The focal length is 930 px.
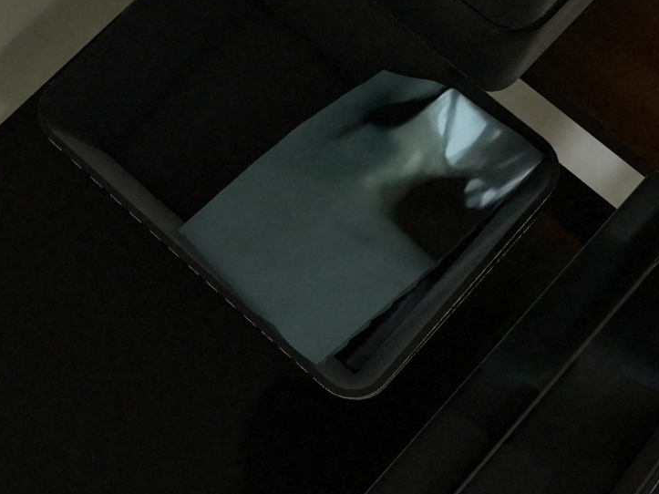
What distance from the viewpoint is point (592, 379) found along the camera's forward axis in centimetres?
66.6

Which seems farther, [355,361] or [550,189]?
[355,361]

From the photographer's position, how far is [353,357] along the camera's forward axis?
0.74 meters

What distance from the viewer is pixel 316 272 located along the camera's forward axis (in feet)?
2.17

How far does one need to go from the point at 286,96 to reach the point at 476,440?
1.081 ft

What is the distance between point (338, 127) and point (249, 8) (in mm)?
185

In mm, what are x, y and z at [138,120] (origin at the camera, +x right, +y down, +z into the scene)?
(-164, -108, 797)

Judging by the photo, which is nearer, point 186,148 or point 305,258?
point 305,258

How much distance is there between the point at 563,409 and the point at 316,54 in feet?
1.20

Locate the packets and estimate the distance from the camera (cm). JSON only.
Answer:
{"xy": [367, 222], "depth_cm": 67.3}

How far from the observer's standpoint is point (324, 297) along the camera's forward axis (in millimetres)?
656

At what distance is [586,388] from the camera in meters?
0.67

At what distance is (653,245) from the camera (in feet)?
2.35

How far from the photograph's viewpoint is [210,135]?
0.79m

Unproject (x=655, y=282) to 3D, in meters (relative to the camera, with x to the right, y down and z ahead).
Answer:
(0.239, 0.026, 0.684)

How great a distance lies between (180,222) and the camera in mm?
760

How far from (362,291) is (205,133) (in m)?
0.23

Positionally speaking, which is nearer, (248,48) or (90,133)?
(90,133)
